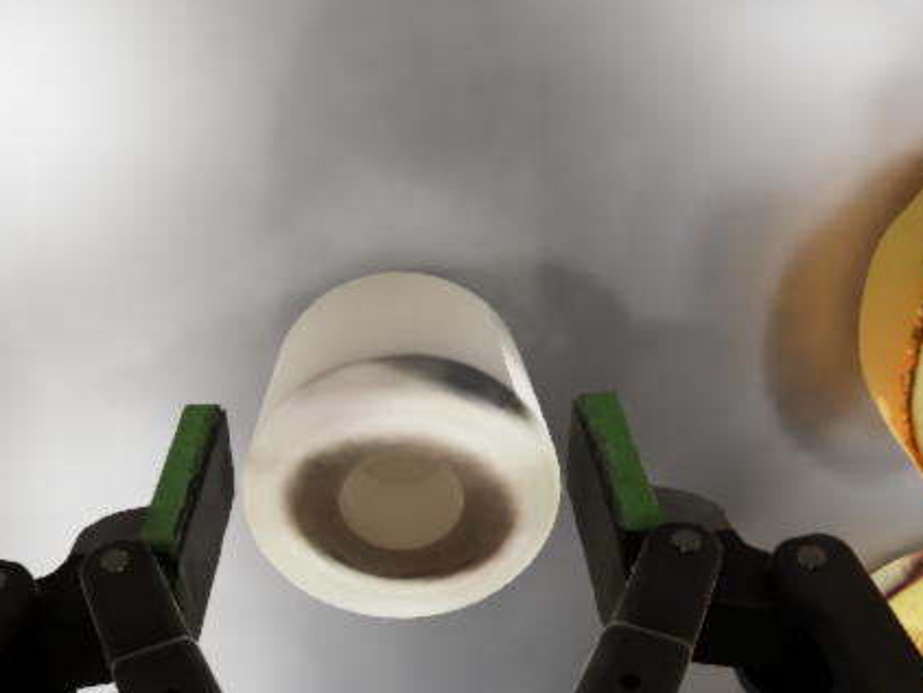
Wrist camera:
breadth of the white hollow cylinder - 5.5cm.
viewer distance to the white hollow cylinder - 13.4cm.
